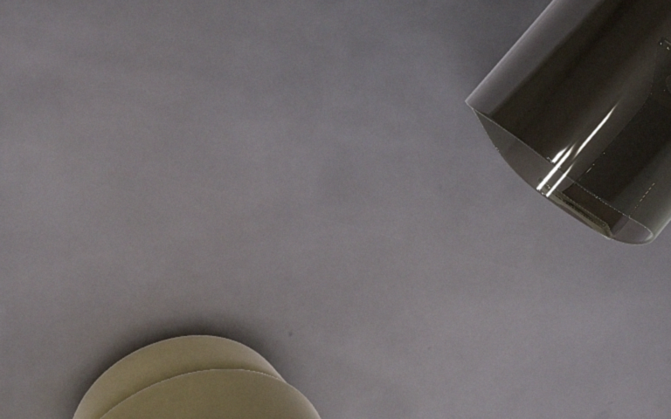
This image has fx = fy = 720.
Say which is more distant from the camera: pixel x=438, y=127 or pixel x=657, y=408. Answer: Pixel x=657, y=408.
Estimate depth: pixel x=389, y=327. Answer: Approximately 0.269 m.
Work out how far pixel x=472, y=206 is from the camera's viewpoint. Answer: Approximately 0.259 m.
Which is farther from the spot the photo was taken from, pixel x=496, y=12 or pixel x=467, y=403? Answer: Pixel x=467, y=403.
What depth would a depth sensor at the camera report for pixel x=13, y=401? Answer: Approximately 0.222 m.
